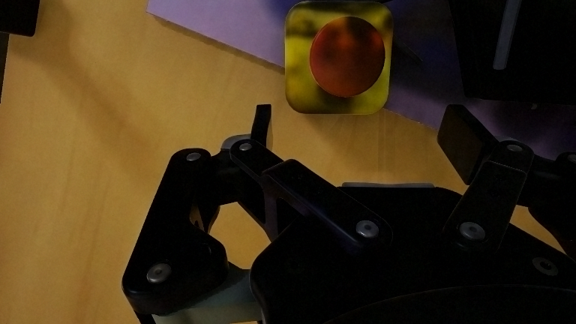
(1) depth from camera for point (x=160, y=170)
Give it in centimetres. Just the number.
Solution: 28.3
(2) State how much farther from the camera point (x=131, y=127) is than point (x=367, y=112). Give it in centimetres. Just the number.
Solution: 6.5
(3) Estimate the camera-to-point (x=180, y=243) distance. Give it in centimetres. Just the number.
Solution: 7.9
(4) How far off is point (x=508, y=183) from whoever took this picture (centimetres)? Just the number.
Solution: 9.1
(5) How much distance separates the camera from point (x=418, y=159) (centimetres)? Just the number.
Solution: 27.6
